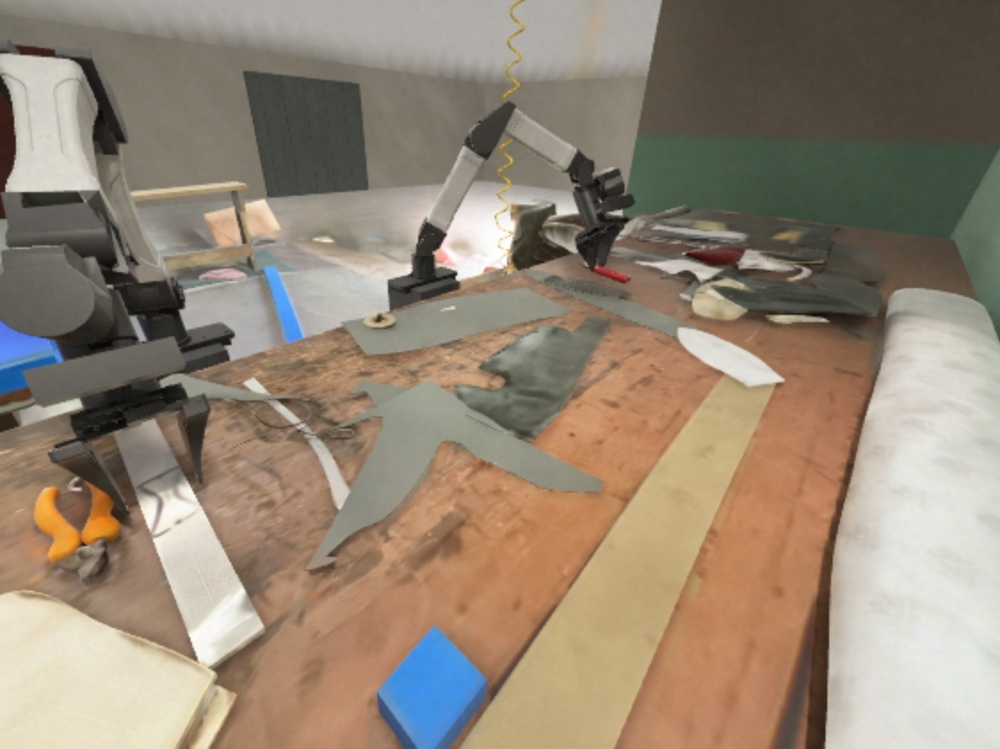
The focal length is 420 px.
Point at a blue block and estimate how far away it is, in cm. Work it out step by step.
Location: (436, 714)
Edges: (397, 667), (465, 725)
Size in the image = √((465 - 397)² + (725 - 667)²) = 89 px
Real size ≈ 5.8 cm
Distance from the camera = focal length · real size / size in the image = 420 · 5.8 / 89 = 27.4 cm
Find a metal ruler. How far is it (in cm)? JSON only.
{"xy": [221, 630], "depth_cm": 33.7}
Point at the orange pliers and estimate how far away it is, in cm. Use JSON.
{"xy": [80, 563], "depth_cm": 37.3}
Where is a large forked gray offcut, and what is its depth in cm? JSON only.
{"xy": [417, 417], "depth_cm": 59.9}
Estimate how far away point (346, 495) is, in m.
0.470
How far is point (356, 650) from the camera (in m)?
0.334
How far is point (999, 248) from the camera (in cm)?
118.8
